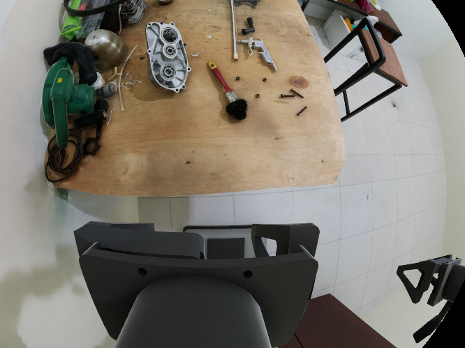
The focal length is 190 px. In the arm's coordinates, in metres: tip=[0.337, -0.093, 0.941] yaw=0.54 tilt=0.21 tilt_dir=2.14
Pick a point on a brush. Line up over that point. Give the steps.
Brush: at (239, 112)
Spot straight below the gripper: (209, 193)
Gap right in the image ≈ 0.075 m
Gap up in the image ≈ 0.210 m
Image right, in the arm's axes = (cos(yaw), sin(yaw)) = (cos(0.54), sin(0.54)) = (0.858, 0.514)
Image up, in the arm's axes = (-sin(yaw), cos(yaw)) = (-0.514, 0.858)
Move = gap right · image right + gap up · image up = 0.075 · (0.858, 0.514) + 0.210 · (-0.514, 0.858) = (-0.044, 0.219) m
New position = tip + move = (0.337, -0.093) + (-0.044, 0.219) = (0.293, 0.126) m
Distance to move = √((-0.044)² + 0.219²) = 0.223 m
Lined up already (within 0.02 m)? 0.223 ≥ 0.02, so no
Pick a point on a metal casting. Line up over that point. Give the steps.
Metal casting: at (160, 43)
Spot straight below the gripper: (209, 193)
Gap right in the image ≈ -0.115 m
Gap up in the image ≈ 0.385 m
Image right, in the arm's axes = (cos(yaw), sin(yaw)) = (cos(0.54), sin(0.54)) = (0.858, 0.514)
Image up, in the arm's axes = (-sin(yaw), cos(yaw)) = (-0.514, 0.858)
Move = gap right · image right + gap up · image up = -0.115 · (0.858, 0.514) + 0.385 · (-0.514, 0.858) = (-0.297, 0.271) m
New position = tip + move = (0.337, -0.093) + (-0.297, 0.271) = (0.040, 0.178) m
Distance to move = √((-0.297)² + 0.271²) = 0.402 m
Lined up already (within 0.02 m)? 0.402 ≥ 0.02, so no
